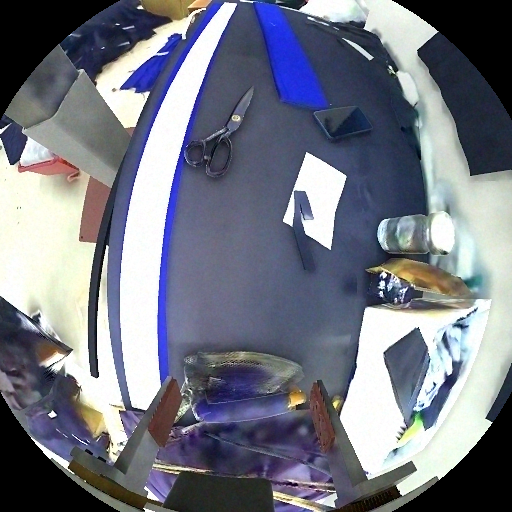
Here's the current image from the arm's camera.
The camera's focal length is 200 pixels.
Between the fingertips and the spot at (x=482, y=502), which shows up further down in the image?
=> the spot at (x=482, y=502)
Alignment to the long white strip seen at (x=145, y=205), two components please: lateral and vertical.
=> 18.5cm left, then 14.0cm up
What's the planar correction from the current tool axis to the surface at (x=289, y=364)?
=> 7.2cm right, then 15.5cm down
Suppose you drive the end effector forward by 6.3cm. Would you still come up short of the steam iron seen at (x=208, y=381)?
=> yes
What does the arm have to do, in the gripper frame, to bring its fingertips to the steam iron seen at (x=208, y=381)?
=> 7.1cm left, then 14.8cm down, then 15.2cm forward
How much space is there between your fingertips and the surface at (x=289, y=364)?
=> 27.1cm
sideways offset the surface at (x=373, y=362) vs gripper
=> 25.3cm right
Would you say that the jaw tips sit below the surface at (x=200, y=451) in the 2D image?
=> no
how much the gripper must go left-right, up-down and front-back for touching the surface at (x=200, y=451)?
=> 10.7cm left, then 33.9cm down, then 10.0cm forward
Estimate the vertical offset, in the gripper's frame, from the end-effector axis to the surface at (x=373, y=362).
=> 16.9cm down
